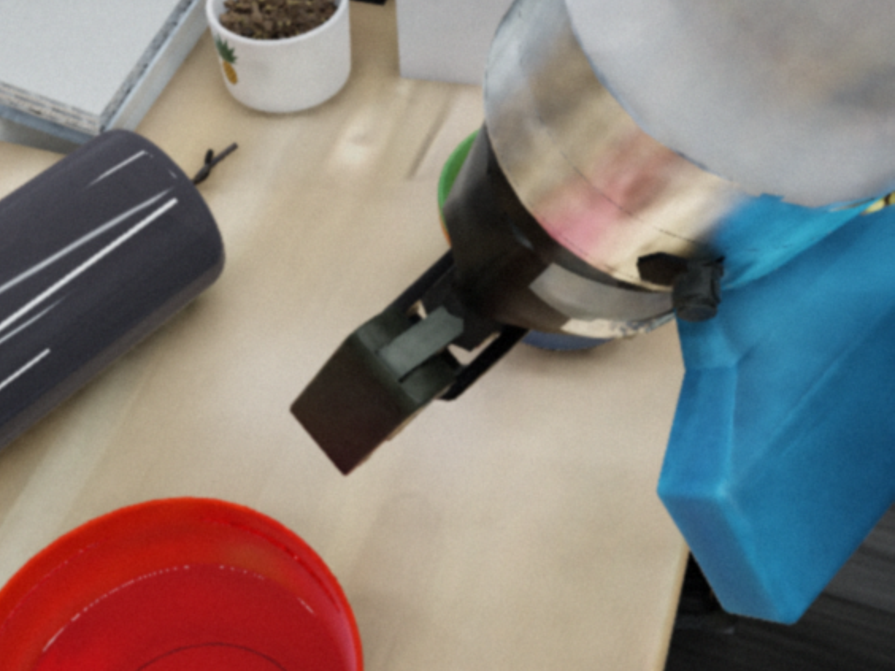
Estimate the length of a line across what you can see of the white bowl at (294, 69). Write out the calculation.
True size ≈ 7.7 cm
Opposite edges: (212, 37), (348, 32)
Apparent size = √((348 - 212)² + (37 - 32)²) = 136 px
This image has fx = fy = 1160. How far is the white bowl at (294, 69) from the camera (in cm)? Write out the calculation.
Depth = focal length · true size / apparent size = 1160 · 7.7 / 136 = 65.7 cm
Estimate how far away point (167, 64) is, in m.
0.70
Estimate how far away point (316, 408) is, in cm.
33.3
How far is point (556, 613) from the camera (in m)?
0.48
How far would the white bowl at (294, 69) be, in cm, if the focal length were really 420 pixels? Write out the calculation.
Depth = focal length · true size / apparent size = 420 · 7.7 / 136 = 23.8 cm
